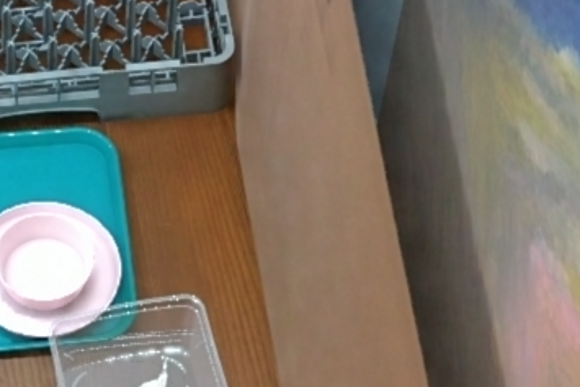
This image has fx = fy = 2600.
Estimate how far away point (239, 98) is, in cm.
318.9
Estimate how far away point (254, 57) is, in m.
3.012
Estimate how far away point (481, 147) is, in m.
2.269
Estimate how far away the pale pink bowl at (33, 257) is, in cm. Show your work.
Physical size: about 11.9 cm
Edge pixels: (20, 303), (63, 217)
Size in pixels = sqrt((63 - 20)^2 + (303 - 217)^2) = 96 px
Depth = focal length * physical size / size in pixels = 2600 * 11.9 / 96 = 322.3 cm
